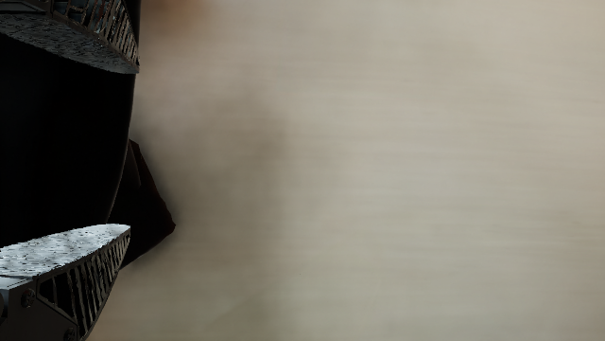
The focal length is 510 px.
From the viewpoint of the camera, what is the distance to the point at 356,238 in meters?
0.34

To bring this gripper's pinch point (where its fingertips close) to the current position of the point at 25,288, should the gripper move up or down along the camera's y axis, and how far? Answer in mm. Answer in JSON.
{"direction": "down", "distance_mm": 37}

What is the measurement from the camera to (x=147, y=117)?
0.31 m

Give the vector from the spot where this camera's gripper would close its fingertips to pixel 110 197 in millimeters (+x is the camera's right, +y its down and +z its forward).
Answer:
(-21, 21, 36)

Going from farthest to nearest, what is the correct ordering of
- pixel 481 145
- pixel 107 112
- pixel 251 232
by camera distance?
pixel 481 145 > pixel 251 232 > pixel 107 112

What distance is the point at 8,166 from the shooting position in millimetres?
189

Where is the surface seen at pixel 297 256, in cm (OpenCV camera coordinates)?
(-0.3, 5.7, 33.6)

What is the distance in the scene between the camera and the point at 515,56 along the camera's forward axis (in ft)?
1.16

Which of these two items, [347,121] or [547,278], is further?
[547,278]

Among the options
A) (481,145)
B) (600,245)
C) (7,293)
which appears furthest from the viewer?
(600,245)

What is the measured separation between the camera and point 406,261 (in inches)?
13.82

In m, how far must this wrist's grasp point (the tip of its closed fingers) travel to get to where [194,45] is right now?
0.13

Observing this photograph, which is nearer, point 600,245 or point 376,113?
point 376,113

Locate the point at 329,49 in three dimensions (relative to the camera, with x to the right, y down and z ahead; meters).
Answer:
(0.018, -0.079, 0.330)

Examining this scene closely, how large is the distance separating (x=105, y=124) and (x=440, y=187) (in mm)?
226

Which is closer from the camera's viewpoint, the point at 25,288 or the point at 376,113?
the point at 25,288

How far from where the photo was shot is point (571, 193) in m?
0.37

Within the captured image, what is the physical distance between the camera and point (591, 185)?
37.4 cm

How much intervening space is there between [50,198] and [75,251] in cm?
6.1

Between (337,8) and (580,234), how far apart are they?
0.24 metres

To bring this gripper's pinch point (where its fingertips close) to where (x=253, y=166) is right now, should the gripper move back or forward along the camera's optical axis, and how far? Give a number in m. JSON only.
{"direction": "forward", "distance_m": 0.127}

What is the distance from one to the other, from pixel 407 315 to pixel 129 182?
207mm

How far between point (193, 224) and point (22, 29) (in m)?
0.20

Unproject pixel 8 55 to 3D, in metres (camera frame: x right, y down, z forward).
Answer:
(-0.111, -0.043, 0.190)

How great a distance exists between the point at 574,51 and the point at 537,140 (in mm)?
69

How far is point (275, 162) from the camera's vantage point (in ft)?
1.08

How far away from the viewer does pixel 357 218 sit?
0.34 m
